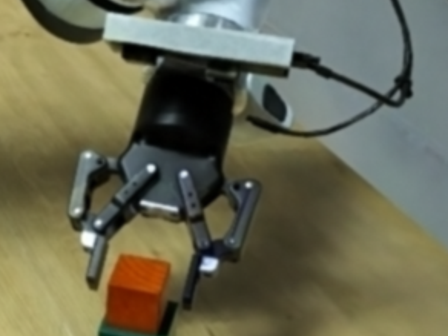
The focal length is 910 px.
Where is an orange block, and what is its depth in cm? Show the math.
Position in the image: (129, 289)
Endpoints: (129, 331), (144, 257)
Span in pixels = sqrt((144 - 129)**2 + (331 - 257)**2) = 76 px
Physical span ~ 5.4 cm
Depth = focal length * physical span / span in pixels = 910 * 5.4 / 76 = 64.7 cm
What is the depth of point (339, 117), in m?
1.541
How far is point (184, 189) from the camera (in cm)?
67.5
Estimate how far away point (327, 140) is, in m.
1.586
